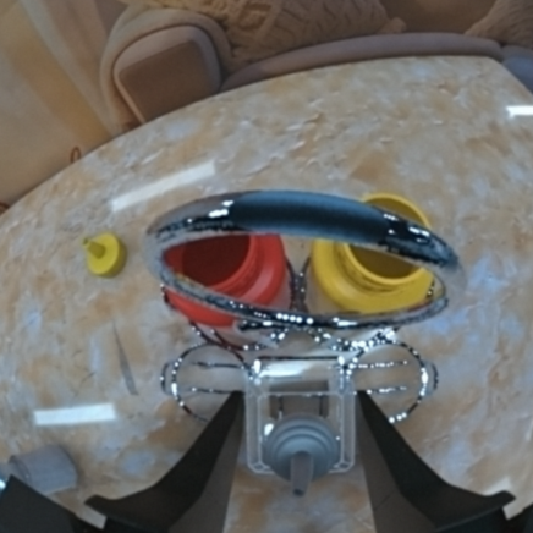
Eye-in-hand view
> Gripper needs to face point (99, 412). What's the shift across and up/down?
Left 16.7 cm, then down 8.8 cm
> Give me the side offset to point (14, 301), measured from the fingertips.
Left 31.9 cm
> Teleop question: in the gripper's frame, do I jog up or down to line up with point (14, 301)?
Down
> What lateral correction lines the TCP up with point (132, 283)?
Left 13.9 cm
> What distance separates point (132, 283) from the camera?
21.2 cm
